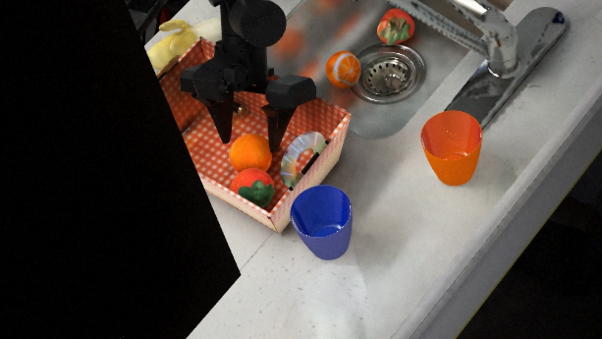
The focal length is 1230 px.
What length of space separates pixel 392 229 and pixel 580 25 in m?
0.411

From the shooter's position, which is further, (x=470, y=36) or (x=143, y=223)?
(x=470, y=36)

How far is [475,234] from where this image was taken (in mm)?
1435

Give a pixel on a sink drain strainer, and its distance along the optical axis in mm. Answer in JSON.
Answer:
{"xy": [384, 83], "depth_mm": 1935}

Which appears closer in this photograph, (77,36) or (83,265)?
(77,36)

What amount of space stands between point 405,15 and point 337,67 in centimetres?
15.1

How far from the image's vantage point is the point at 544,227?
7.341 ft

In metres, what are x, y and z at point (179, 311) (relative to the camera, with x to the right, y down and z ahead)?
(-0.094, 0.109, 0.942)

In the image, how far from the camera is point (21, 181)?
72.4 cm

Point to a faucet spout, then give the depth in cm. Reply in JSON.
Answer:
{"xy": [481, 47], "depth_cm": 163.9}

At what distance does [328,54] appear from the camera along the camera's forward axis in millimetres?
1933

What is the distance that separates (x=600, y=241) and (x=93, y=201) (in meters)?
1.688

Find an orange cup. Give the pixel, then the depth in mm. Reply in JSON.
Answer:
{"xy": [444, 143], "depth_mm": 1602}

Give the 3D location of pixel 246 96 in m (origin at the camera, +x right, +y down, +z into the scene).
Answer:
(-0.074, -0.100, 1.688)

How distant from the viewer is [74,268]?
0.807 meters

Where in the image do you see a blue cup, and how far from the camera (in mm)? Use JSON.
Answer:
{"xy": [319, 213], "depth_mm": 1568}

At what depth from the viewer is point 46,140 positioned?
725 mm

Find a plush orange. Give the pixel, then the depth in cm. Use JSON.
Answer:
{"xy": [242, 157], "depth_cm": 160.8}

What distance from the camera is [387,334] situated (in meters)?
1.490

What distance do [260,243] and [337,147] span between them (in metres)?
0.159

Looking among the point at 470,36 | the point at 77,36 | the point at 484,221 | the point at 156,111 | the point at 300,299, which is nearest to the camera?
the point at 77,36

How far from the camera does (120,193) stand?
80.9cm
